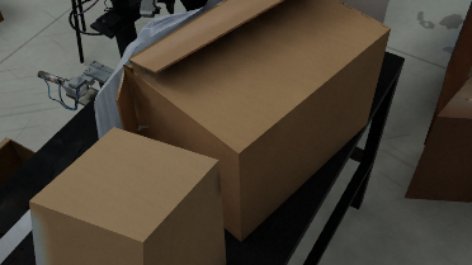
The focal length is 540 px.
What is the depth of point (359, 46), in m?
1.310
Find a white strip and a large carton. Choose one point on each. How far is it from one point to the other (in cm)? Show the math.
White strip: at (4, 247), depth ≈ 135.8 cm
Large carton: at (278, 61), depth ≈ 127.3 cm
Difference in the image plane ≈ 82.2 cm
Depth difference = 135.8 - 127.3 = 8.5 cm
Straight-line distance = √(difference in the image plane² + depth difference²) = √(82.2² + 8.5²) = 82.6 cm
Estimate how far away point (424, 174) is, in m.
2.373
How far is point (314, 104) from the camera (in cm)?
124.9
